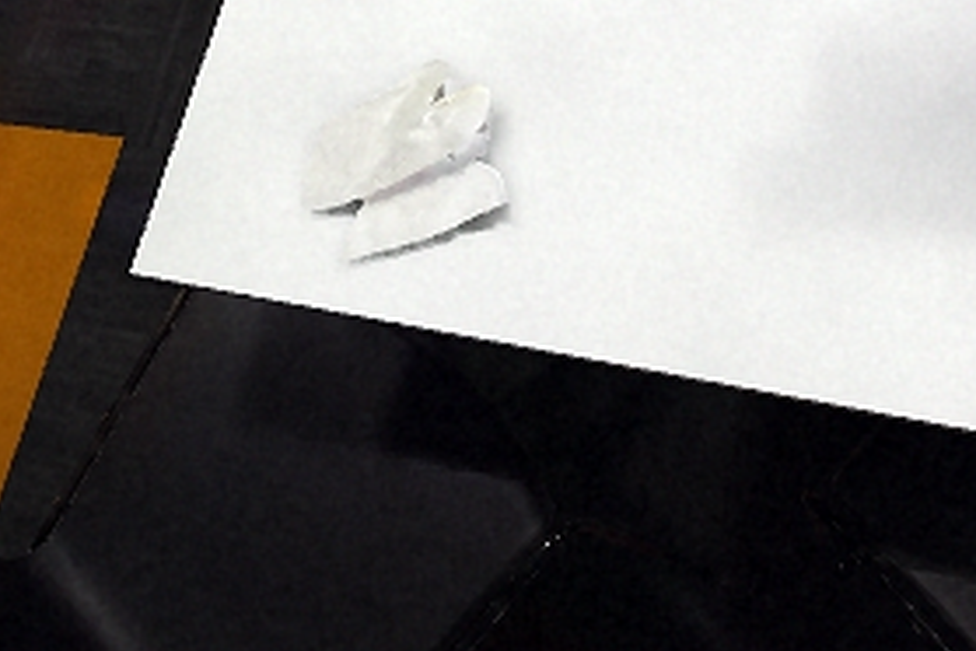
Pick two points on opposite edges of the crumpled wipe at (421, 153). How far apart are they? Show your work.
Physical size ≈ 15.7 cm
Edge pixels: (311, 209), (489, 120)
Size in the image = √((489 - 311)² + (209 - 120)²) = 199 px
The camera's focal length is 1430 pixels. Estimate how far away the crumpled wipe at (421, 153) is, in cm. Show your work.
Distance from the camera = focal length × physical size / size in the image = 1430 × 15.7 / 199 = 112.8 cm
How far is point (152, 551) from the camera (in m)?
1.37
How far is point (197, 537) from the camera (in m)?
1.36
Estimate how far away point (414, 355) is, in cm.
135.4
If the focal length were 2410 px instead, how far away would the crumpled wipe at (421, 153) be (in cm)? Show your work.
Distance from the camera = focal length × physical size / size in the image = 2410 × 15.7 / 199 = 190.1 cm
